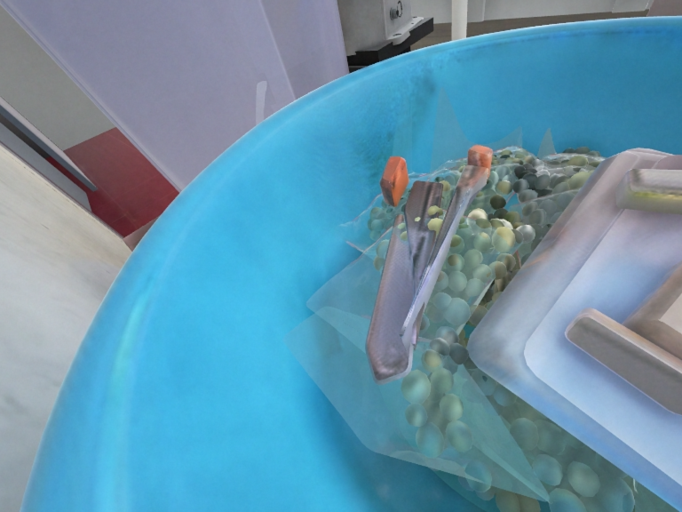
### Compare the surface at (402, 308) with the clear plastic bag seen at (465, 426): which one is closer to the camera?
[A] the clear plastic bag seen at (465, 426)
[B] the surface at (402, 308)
A

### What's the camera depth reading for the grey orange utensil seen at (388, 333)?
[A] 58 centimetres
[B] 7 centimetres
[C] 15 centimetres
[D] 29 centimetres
B

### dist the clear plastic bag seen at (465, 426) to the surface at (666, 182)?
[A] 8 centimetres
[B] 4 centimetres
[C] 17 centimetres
A

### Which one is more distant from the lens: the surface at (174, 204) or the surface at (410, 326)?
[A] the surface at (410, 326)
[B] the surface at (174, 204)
B

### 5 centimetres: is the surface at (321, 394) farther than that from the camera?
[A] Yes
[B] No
A

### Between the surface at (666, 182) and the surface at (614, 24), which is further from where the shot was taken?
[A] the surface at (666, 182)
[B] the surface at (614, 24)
B

